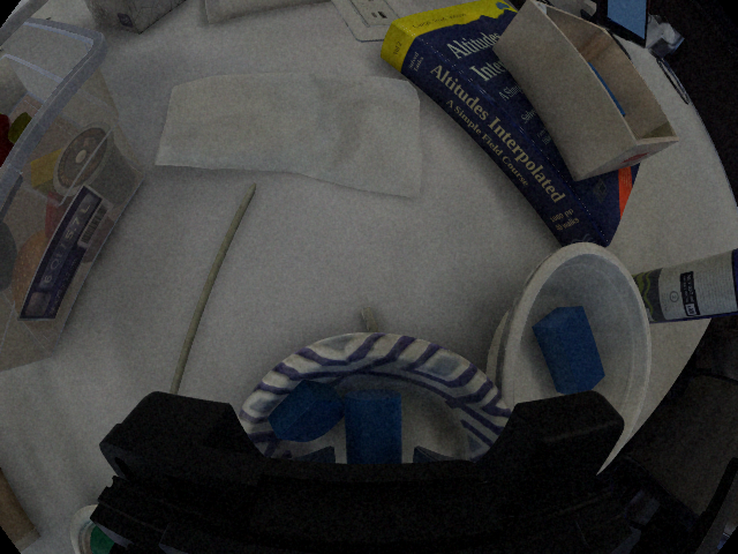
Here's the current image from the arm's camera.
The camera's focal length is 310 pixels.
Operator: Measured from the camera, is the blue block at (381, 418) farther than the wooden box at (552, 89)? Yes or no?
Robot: No.
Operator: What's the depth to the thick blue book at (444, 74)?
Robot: 19.0cm.
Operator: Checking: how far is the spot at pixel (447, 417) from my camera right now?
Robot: 15.5cm.
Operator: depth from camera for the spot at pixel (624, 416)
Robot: 15.2cm.
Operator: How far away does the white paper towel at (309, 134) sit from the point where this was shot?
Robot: 18.1cm.
